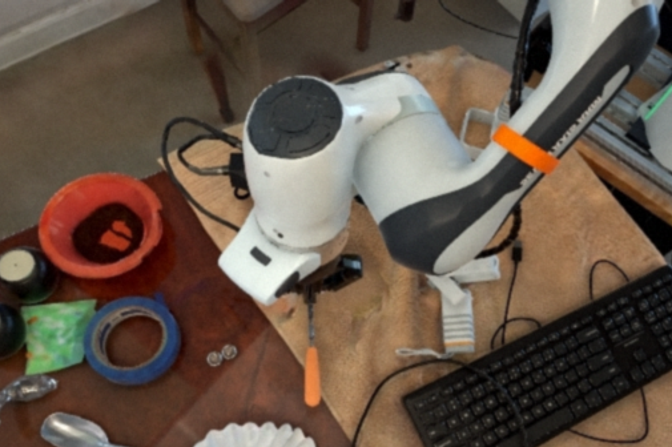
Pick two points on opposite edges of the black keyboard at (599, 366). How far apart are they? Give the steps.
True span ≈ 13.6 cm
Endpoints: (568, 311), (619, 400)
Apparent span = √((619 - 568)² + (400 - 311)²) = 103 px
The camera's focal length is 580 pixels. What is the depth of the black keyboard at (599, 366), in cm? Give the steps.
Depth = focal length · true span / apparent span = 580 · 13.6 / 103 = 76.6 cm
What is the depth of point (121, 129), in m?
1.731
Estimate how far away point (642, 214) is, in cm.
102.4
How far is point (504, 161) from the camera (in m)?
0.421
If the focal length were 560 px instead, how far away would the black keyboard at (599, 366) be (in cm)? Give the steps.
Depth = focal length · true span / apparent span = 560 · 13.6 / 103 = 73.9 cm
